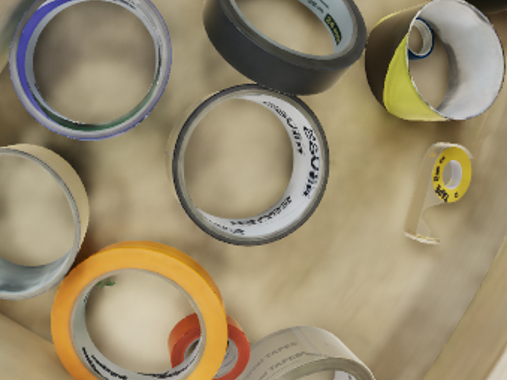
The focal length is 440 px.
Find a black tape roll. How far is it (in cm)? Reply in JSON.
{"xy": [311, 184], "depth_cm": 24.3}
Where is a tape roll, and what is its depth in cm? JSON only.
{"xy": [24, 29], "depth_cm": 20.8}
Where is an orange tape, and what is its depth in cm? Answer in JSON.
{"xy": [84, 350], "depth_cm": 23.6}
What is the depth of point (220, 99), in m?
0.225
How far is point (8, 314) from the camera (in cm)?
25.1
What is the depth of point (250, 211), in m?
0.280
